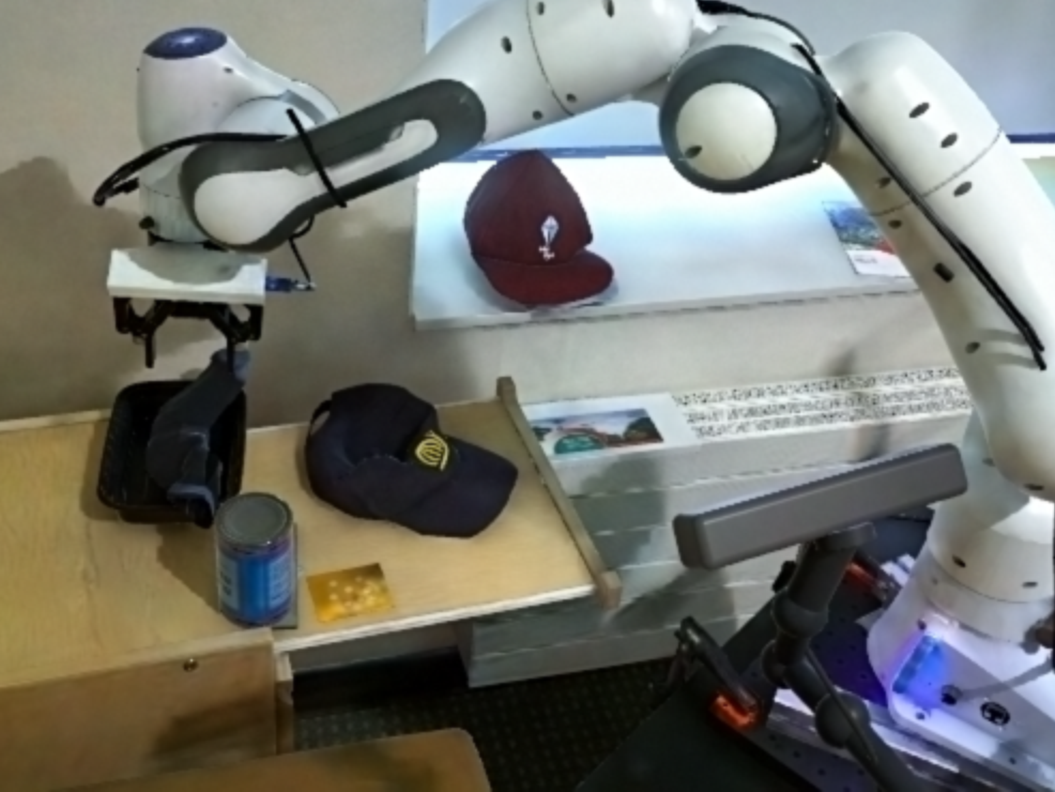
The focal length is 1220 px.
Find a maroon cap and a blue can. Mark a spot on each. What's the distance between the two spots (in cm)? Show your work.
Maroon cap: at (529, 227), depth ≈ 164.7 cm
Blue can: at (257, 602), depth ≈ 118.4 cm
Offset across the image ≈ 49.0 cm
Depth offset = 164.7 - 118.4 = 46.3 cm
Straight-line distance = sqrt(offset across the image^2 + depth offset^2) = sqrt(49.0^2 + 46.3^2) = 67.4 cm
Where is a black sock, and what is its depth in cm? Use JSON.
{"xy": [185, 486], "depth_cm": 124.5}
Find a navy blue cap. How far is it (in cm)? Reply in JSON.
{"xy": [396, 469], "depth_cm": 138.7}
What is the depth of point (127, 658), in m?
1.16
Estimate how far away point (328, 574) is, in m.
1.32
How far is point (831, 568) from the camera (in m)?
0.67
